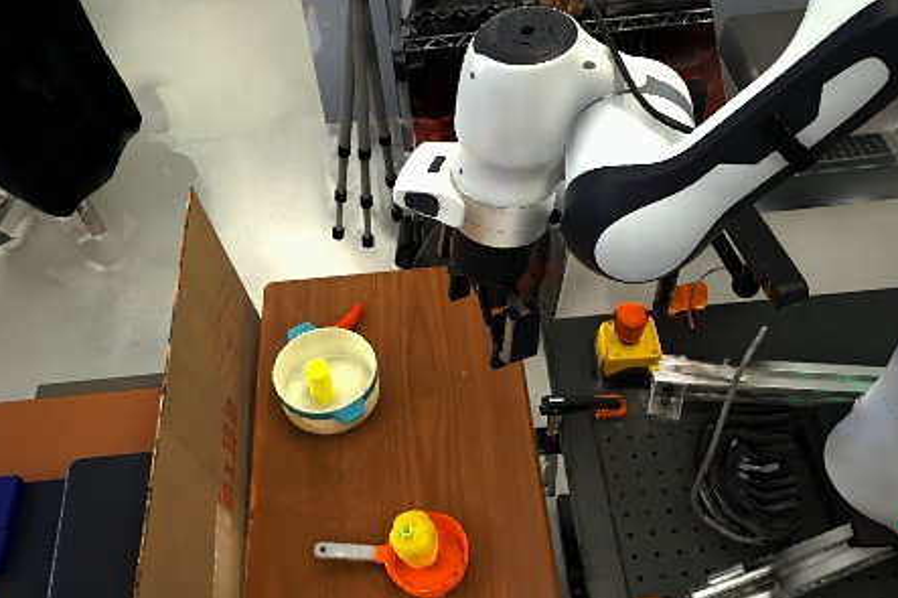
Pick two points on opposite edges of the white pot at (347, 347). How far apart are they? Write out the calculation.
True size ≈ 12.9 cm
Edge pixels: (272, 371), (378, 389)
Size in pixels = √((378 - 272)² + (389 - 371)²) = 108 px
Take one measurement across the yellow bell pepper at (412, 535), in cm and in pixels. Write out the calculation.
True size ≈ 5.7 cm
Edge pixels: (396, 519), (435, 558)
Size in pixels = √((435 - 396)² + (558 - 519)²) = 55 px
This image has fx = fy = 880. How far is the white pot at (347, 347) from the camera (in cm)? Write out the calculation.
Distance = focal length · true size / size in pixels = 880 · 12.9 / 108 = 105.1 cm
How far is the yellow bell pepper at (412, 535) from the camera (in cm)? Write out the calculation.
Distance = focal length · true size / size in pixels = 880 · 5.7 / 55 = 91.2 cm
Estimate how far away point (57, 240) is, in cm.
210.9
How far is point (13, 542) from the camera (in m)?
1.06
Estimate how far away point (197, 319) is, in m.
1.02
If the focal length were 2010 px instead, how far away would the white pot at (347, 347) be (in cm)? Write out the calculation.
Distance = focal length · true size / size in pixels = 2010 · 12.9 / 108 = 240.1 cm
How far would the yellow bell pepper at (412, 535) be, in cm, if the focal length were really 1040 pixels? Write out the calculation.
Distance = focal length · true size / size in pixels = 1040 · 5.7 / 55 = 107.8 cm
